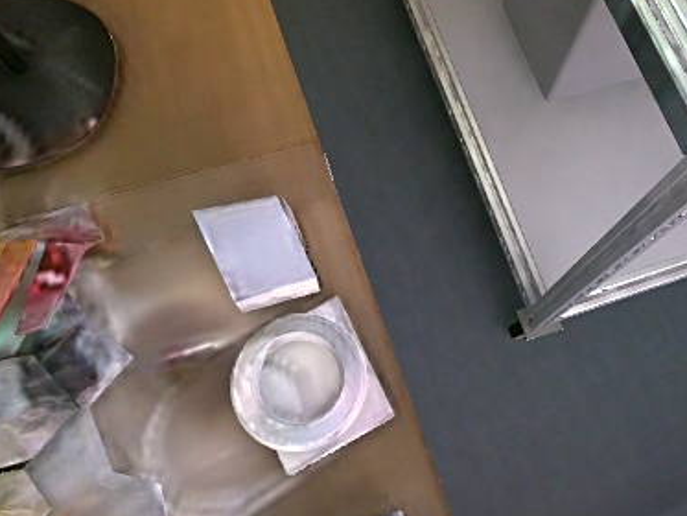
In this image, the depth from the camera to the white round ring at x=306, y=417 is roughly 22.0 inches.
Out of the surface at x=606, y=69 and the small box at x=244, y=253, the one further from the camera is the surface at x=606, y=69.
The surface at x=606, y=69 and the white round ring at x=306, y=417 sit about 41.1 inches from each other.
